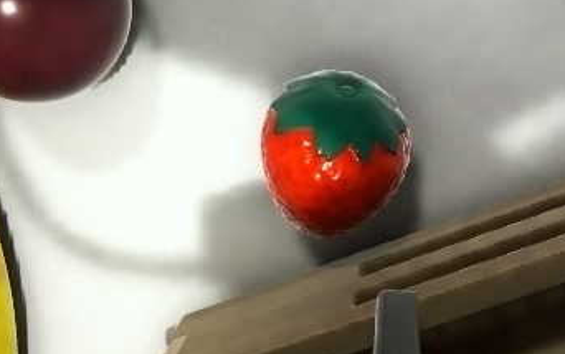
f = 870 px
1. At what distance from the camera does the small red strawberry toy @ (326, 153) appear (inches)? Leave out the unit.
9
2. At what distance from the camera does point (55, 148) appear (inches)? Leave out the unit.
11
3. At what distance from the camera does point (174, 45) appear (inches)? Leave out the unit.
11
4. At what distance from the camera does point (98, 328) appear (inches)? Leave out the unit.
12
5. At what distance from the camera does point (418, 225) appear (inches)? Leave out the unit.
11
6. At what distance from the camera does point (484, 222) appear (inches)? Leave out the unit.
10
